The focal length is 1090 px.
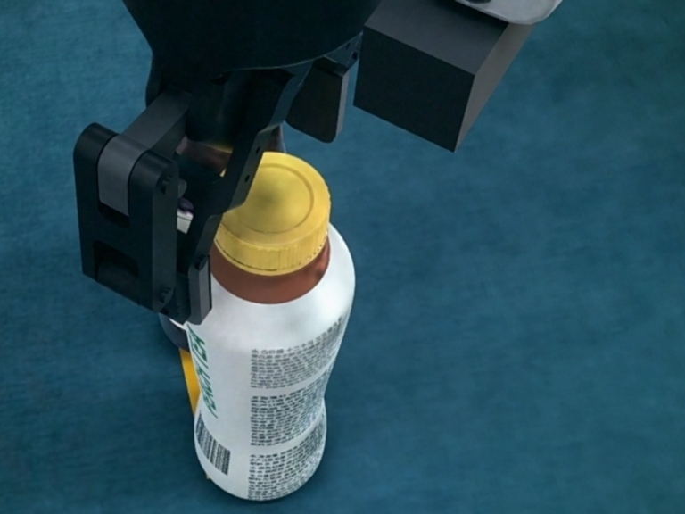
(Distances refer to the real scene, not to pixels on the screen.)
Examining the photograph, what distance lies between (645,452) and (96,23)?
42.4cm

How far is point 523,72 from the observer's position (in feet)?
2.321

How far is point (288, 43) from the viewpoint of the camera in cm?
26.7

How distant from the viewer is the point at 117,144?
10.73 inches

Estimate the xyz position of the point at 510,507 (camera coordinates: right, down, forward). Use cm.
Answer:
(8.4, 12.5, 55.1)

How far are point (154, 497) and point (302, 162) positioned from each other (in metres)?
0.235

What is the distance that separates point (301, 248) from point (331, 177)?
29.0 centimetres

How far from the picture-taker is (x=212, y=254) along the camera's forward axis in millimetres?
388

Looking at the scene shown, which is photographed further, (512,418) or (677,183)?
(677,183)

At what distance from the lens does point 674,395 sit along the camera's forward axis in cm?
59.2

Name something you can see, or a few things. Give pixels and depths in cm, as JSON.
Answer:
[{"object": "white bottle", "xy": [246, 366], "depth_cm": 40.5}]

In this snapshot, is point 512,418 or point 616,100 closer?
point 512,418

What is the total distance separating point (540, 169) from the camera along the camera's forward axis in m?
0.666

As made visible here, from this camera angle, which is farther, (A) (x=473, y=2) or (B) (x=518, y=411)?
(B) (x=518, y=411)

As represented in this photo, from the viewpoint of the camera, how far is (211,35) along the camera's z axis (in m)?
0.264

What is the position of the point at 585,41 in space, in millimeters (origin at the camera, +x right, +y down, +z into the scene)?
(160, -142, 726)

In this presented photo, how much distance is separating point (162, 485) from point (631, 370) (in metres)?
0.257

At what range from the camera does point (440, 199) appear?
64.9 cm
